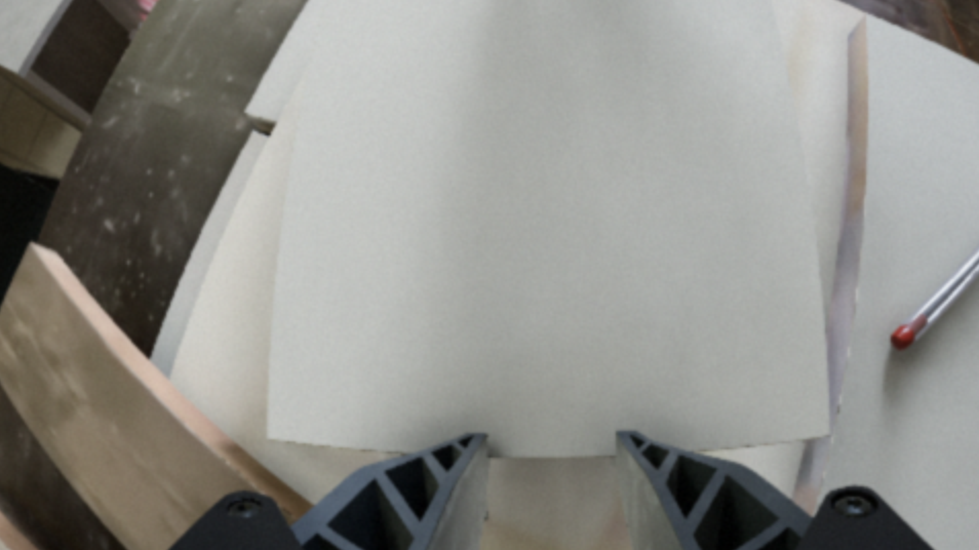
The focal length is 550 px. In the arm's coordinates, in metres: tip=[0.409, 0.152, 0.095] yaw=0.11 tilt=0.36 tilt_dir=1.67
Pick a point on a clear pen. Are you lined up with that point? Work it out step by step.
Clear pen: at (963, 280)
Where the gripper would land: (550, 437)
Gap right in the picture ~ 0.138 m
Gap up in the picture ~ 0.039 m
Picture right, in the arm's axes = (cos(yaw), sin(yaw)) = (cos(0.11), sin(0.11)) = (0.994, 0.110)
Picture up, in the arm's axes = (-sin(yaw), cos(yaw)) = (-0.110, 0.994)
Move = gap right * picture right + gap up * picture up = 0.138 * (0.994, 0.110) + 0.039 * (-0.110, 0.994) = (0.133, 0.054) m
Target = tip + move = (0.409, 0.152) + (0.133, 0.054) = (0.542, 0.206) m
Distance to move = sqrt(0.133**2 + 0.054**2) = 0.144 m
Lined up (within 0.02 m)? 0.144 >= 0.02, so no
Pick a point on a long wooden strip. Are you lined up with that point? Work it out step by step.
Long wooden strip: at (126, 401)
Where the gripper would land: (550, 437)
Gap right in the picture ~ -0.144 m
Gap up in the picture ~ 0.002 m
Picture right, in the arm's axes = (cos(yaw), sin(yaw)) = (cos(0.11), sin(0.11)) = (0.994, 0.110)
Picture up, in the arm's axes = (-sin(yaw), cos(yaw)) = (-0.110, 0.994)
Move = gap right * picture right + gap up * picture up = -0.144 * (0.994, 0.110) + 0.002 * (-0.110, 0.994) = (-0.143, -0.014) m
Target = tip + move = (0.409, 0.152) + (-0.143, -0.014) = (0.266, 0.138) m
Distance to move = sqrt((-0.143)**2 + (-0.014)**2) = 0.144 m
Lined up (within 0.02 m)? 0.144 >= 0.02, so no
